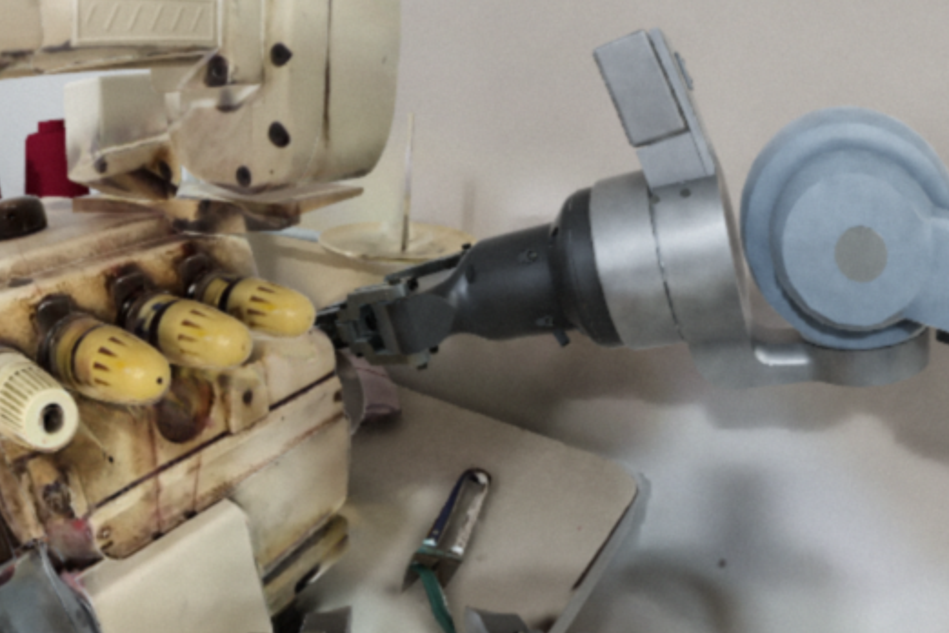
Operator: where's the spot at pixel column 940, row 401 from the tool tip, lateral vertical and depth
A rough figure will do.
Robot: 14 inches to the right / 3 inches up / 3 inches forward
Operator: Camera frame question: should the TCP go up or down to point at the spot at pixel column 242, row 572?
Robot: up
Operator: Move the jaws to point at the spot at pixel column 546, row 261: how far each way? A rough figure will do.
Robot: 2 inches to the right / 5 inches up
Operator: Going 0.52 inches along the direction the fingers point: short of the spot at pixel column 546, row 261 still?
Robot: yep
